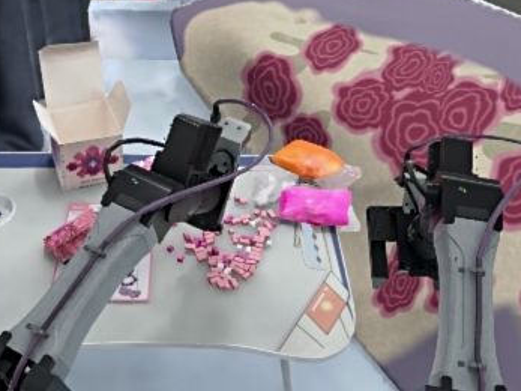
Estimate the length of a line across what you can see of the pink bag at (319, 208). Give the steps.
Physical span ≈ 12.1 cm
Opposite edges: (279, 206), (352, 211)
Span in the image = sqrt((352 - 279)^2 + (211 - 206)^2) = 73 px
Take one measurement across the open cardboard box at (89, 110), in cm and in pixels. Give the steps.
Physical span ≈ 15.2 cm
Opposite edges: (42, 126), (128, 97)
Span in the image = sqrt((128 - 42)^2 + (126 - 97)^2) = 91 px
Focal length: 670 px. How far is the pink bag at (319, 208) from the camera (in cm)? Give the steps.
Distance from the camera = focal length * physical span / span in the image = 670 * 12.1 / 73 = 111.1 cm
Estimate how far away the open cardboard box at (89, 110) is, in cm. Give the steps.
Distance from the camera = focal length * physical span / span in the image = 670 * 15.2 / 91 = 111.9 cm
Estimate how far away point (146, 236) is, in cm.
72.6
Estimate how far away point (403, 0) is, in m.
1.863
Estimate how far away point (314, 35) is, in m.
1.680
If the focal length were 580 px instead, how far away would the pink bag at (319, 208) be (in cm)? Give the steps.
Distance from the camera = focal length * physical span / span in the image = 580 * 12.1 / 73 = 96.1 cm
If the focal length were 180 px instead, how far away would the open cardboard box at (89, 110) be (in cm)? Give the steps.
Distance from the camera = focal length * physical span / span in the image = 180 * 15.2 / 91 = 30.1 cm
